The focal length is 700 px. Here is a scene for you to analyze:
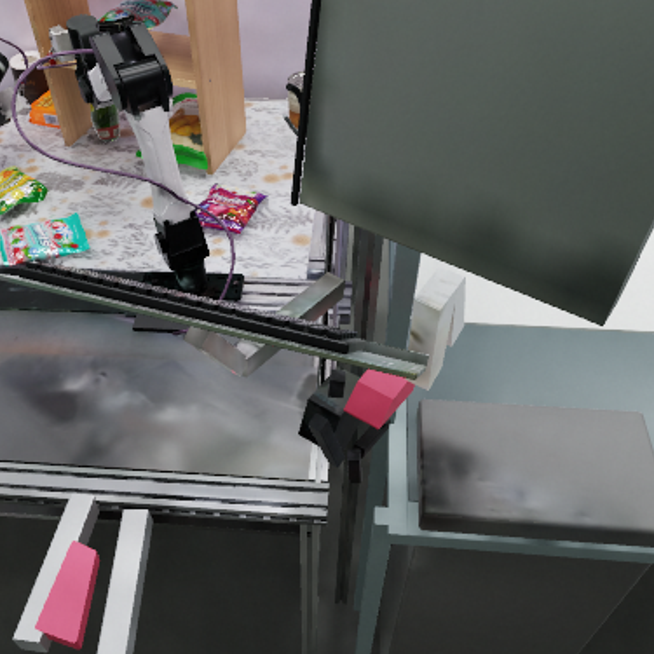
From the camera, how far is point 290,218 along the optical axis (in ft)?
5.078

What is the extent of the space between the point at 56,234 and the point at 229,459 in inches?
26.92

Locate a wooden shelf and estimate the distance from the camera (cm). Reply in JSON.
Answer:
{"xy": [204, 61], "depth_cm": 150.8}

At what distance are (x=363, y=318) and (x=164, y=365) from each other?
0.413 m

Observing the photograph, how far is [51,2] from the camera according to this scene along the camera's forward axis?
1586 millimetres

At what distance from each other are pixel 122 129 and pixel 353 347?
134.1cm

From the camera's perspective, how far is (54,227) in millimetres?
1481

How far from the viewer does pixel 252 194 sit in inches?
61.63

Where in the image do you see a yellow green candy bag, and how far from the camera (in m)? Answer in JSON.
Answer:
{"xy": [9, 180], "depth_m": 1.601}

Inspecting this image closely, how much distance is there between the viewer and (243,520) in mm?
1098

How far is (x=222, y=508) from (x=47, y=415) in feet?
1.177

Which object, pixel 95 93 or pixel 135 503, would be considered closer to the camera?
pixel 135 503

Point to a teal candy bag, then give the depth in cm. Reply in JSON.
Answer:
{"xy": [147, 11], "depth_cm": 155.8}

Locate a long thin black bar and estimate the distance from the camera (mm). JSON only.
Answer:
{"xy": [152, 295], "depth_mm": 720}

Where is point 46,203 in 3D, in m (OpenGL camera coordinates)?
(-0.634, 0.278, -1.582)

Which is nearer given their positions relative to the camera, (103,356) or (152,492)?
(152,492)

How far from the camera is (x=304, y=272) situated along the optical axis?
1.420 meters

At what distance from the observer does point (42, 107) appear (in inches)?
71.10

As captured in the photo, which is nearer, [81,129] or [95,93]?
[95,93]

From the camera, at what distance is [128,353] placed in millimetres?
1259

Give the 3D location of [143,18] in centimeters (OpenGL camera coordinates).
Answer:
(-39.2, 65.1, -154.6)
